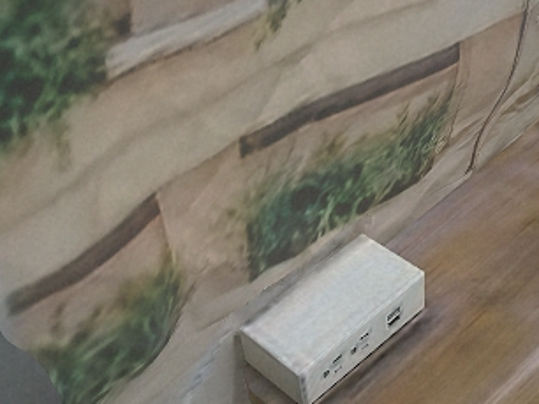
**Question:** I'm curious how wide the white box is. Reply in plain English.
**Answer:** To fit around the white box, the fingers should spread 81 millimetres.

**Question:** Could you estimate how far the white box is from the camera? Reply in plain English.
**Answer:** The camera is separated from the white box by 683 millimetres.

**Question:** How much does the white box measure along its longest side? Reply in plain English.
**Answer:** Along its longest axis, the white box measures 147 millimetres.

